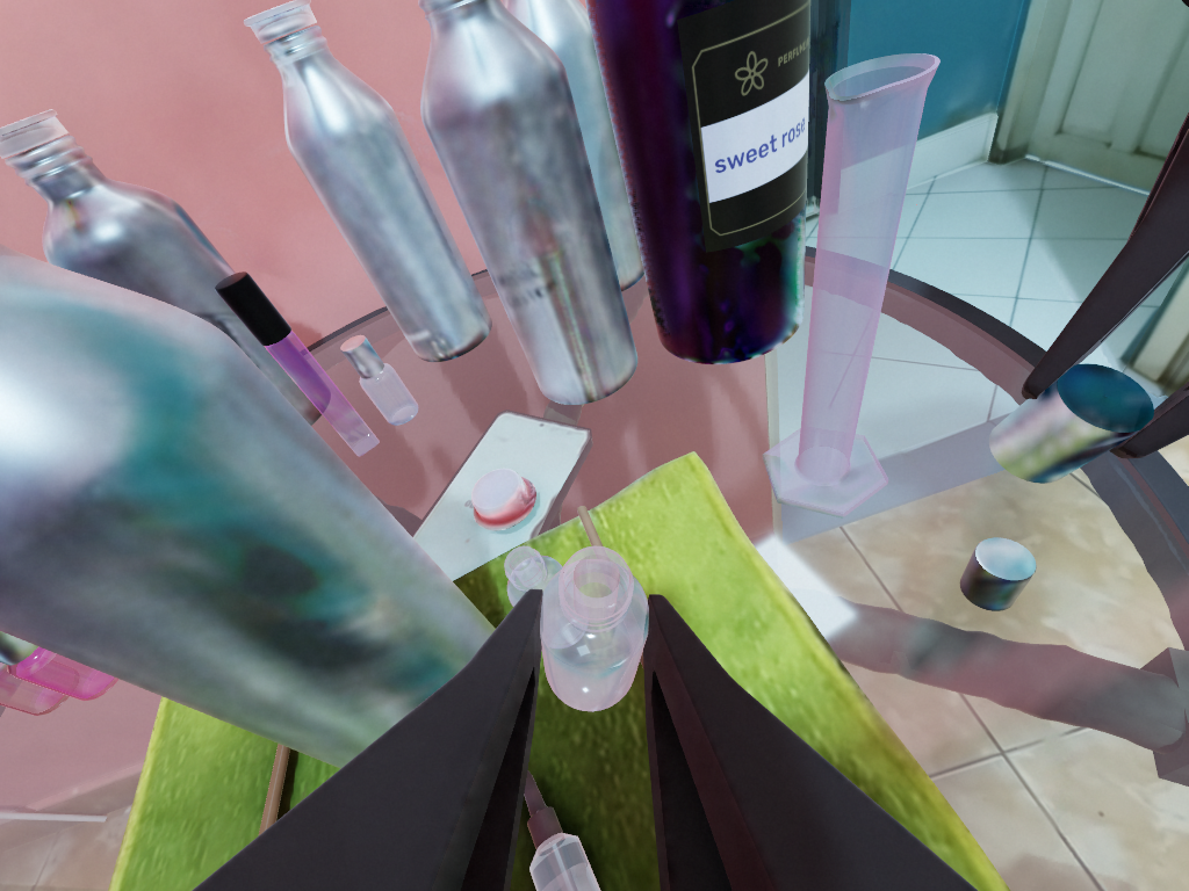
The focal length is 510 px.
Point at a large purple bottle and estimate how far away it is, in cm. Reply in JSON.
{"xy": [725, 224], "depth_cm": 24.3}
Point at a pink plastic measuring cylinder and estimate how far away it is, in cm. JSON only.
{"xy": [848, 276], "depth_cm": 15.2}
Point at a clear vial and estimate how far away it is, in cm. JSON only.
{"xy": [611, 618], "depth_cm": 9.3}
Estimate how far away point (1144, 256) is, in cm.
8.7
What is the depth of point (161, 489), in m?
0.084
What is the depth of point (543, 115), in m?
0.212
